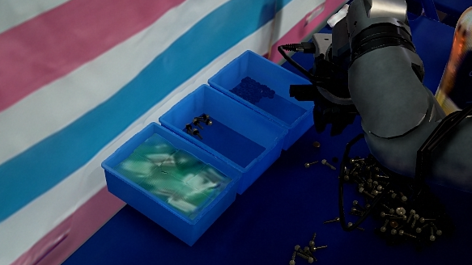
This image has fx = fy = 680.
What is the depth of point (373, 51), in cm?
61.9
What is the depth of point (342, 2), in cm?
130.2
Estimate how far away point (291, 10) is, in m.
1.105
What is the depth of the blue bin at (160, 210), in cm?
79.1
